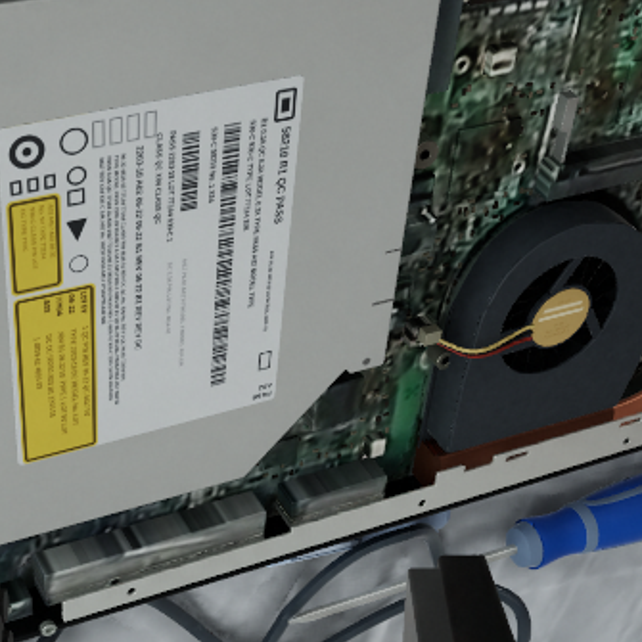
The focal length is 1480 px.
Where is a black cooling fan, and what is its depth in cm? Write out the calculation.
Position in the image: (600, 296)
Endpoints: (475, 446), (619, 214)
Size in pixels = sqrt((619 - 475)^2 + (446 - 214)^2) = 273 px
Real size ≈ 7.2 cm
Depth = focal length * real size / size in pixels = 1480 * 7.2 / 273 = 39.0 cm
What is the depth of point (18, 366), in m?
0.314
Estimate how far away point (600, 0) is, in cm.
33.7
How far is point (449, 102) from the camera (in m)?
0.336
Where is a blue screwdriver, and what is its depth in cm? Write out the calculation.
Position in the image: (627, 510)
Endpoints: (611, 483), (631, 543)
Size in pixels = sqrt((631 - 611)^2 + (543 - 483)^2) = 63 px
Real size ≈ 2.0 cm
Depth = focal length * real size / size in pixels = 1480 * 2.0 / 63 = 47.0 cm
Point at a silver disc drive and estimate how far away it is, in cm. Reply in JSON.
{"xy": [52, 301], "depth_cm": 30.7}
